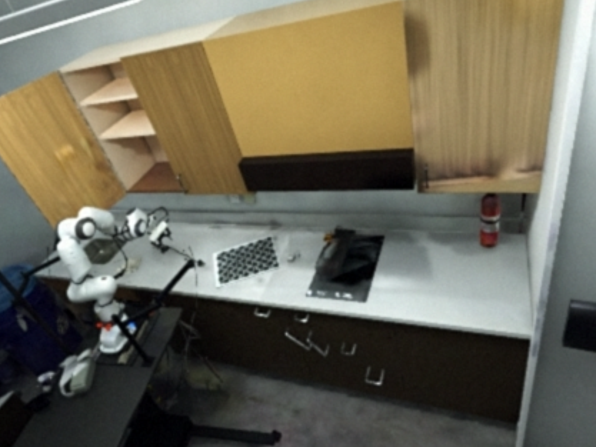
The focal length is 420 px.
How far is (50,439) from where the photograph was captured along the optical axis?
1911mm

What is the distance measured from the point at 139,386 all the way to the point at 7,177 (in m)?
2.05

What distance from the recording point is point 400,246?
230.4 cm

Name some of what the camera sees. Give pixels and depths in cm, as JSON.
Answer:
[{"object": "wooden cupboard door", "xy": [45, 140], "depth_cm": 203.9}, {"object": "wall cupboard", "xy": [99, 93], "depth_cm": 220.4}, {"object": "checkerboard calibration board", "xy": [257, 253], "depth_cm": 251.2}]

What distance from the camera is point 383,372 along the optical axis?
226.9 centimetres

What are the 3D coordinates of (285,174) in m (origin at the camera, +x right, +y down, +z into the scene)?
(-0.060, -0.219, 1.892)

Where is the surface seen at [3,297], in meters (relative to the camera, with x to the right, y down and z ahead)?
(-2.342, 0.591, 3.205)

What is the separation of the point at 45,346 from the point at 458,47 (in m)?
3.36

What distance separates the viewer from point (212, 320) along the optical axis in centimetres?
256.9

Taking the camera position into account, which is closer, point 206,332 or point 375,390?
point 375,390

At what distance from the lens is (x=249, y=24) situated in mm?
1678

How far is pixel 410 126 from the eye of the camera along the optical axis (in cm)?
162.8

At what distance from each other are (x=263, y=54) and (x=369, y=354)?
61.74 inches

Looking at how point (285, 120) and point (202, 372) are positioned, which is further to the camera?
point (202, 372)

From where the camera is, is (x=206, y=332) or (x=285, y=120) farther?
(x=206, y=332)

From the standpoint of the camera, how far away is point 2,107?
73.30 inches

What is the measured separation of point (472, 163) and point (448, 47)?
1.488 ft

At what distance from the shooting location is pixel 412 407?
247.9 centimetres
